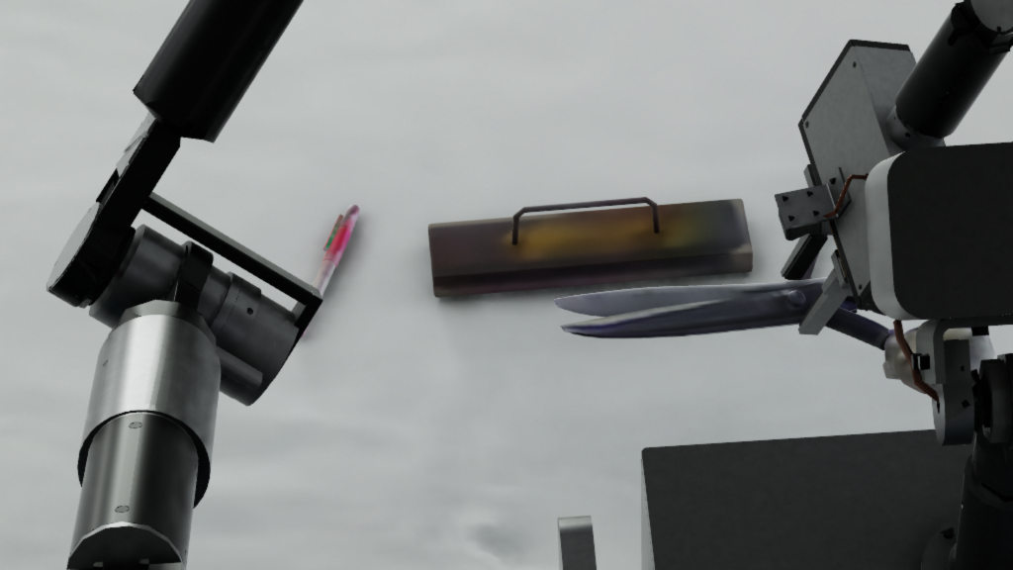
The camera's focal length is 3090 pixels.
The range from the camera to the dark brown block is 7.2 ft.
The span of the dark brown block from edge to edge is 0.2 ft.
